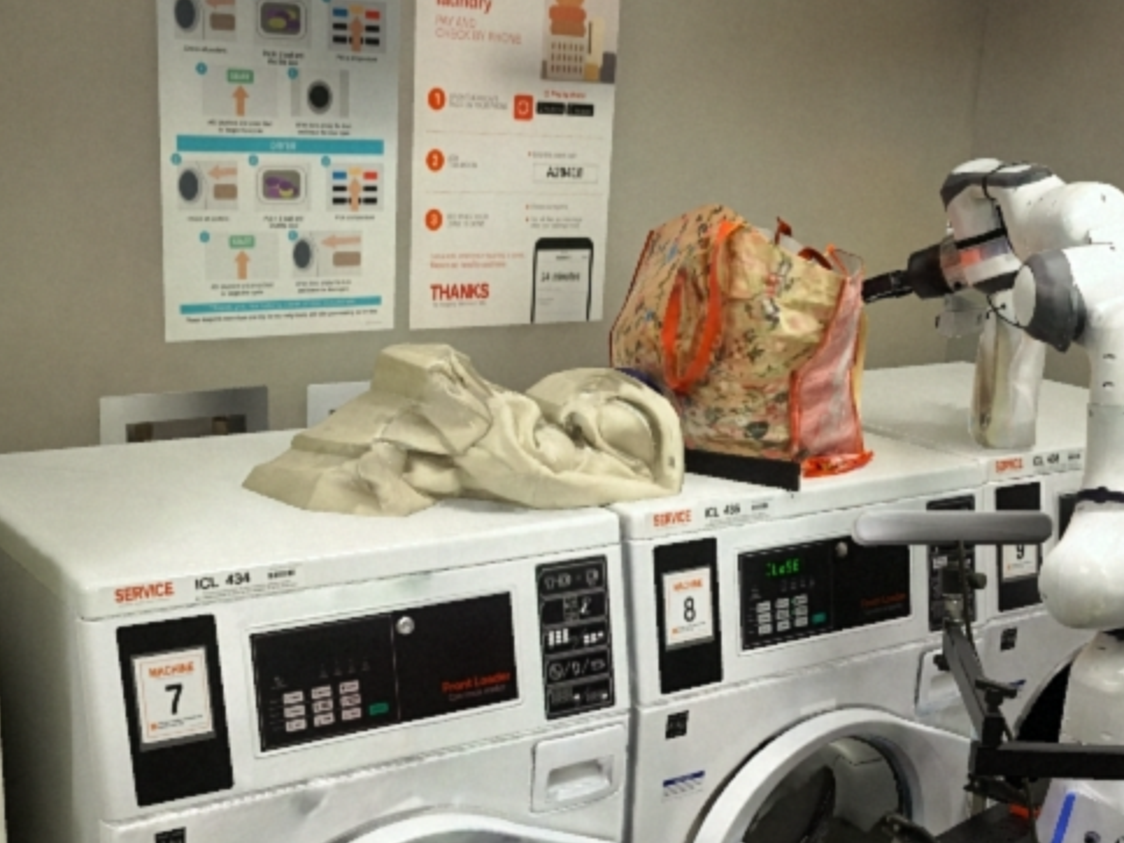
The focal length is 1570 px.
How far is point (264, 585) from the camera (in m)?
1.705
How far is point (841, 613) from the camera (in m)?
2.217
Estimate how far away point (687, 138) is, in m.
2.877
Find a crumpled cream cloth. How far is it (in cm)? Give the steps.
Position in the image: (459, 443)
Edges: (307, 429), (681, 429)
Apparent size = 681 - 307 = 374 px
Physical size ≈ 49.0 cm
Depth = focal length · physical size / apparent size = 1570 · 49.0 / 374 = 205.7 cm
